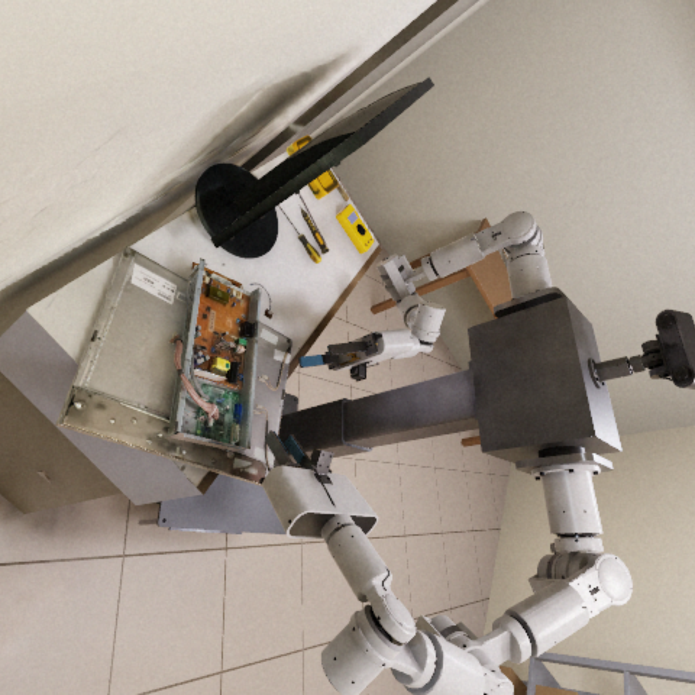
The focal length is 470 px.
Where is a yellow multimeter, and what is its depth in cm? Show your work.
Location: (362, 238)
Edge pixels: (342, 208), (368, 248)
Size in the image = sqrt((368 - 342)^2 + (248 - 208)^2) = 48 px
Real size: about 12.7 cm
Depth = focal length * real size / size in the image = 470 * 12.7 / 48 = 124.4 cm
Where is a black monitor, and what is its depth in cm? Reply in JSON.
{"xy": [239, 229], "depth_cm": 77.3}
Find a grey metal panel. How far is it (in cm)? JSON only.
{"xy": [139, 327], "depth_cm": 74.1}
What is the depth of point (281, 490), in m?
0.625
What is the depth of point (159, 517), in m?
1.494
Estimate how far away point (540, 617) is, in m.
0.750
